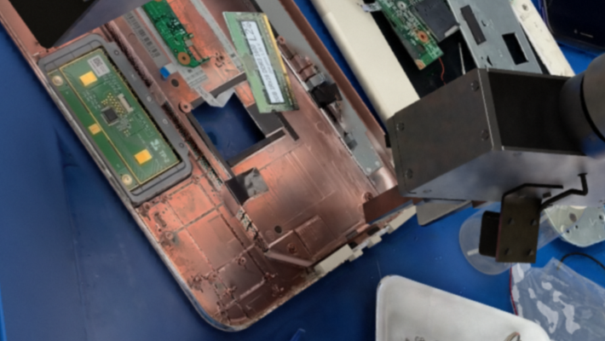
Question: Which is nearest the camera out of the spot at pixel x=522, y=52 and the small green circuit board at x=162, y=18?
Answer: the small green circuit board at x=162, y=18

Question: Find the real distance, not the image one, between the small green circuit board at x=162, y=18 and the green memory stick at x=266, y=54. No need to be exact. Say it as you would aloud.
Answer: seven centimetres

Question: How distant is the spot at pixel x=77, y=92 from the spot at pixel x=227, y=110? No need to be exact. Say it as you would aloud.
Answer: ten centimetres

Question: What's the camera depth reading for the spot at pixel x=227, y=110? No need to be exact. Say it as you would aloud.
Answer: one hundred twelve centimetres

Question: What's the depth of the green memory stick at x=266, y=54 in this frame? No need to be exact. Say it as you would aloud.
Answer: one hundred fourteen centimetres

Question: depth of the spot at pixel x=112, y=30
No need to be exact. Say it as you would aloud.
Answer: one hundred nine centimetres

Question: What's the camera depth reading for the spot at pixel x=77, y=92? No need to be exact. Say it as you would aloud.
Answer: one hundred six centimetres

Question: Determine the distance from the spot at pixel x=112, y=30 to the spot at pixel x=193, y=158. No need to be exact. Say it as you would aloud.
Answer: nine centimetres

